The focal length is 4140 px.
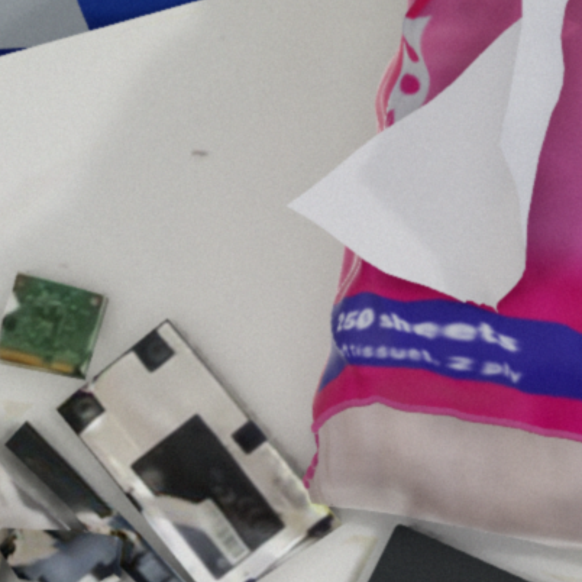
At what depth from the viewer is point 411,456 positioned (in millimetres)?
1101

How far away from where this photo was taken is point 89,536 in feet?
3.791

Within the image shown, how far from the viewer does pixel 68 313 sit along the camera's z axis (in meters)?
1.184

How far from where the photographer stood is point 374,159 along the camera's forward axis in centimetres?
106.8

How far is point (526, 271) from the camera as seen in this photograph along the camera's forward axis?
1.072 metres

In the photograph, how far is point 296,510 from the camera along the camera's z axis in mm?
1154

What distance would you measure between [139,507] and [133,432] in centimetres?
2.2

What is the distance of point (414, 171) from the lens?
1070mm

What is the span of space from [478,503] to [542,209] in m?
0.086

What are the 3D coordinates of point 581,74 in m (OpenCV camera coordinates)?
(0.076, -0.057, 1.085)

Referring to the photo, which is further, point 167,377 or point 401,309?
point 167,377

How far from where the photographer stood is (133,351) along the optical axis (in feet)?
3.863

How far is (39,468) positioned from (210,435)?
5.0 centimetres

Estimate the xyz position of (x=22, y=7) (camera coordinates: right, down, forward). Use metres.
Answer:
(-0.084, -0.088, 1.291)

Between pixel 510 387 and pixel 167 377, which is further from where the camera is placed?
pixel 167 377
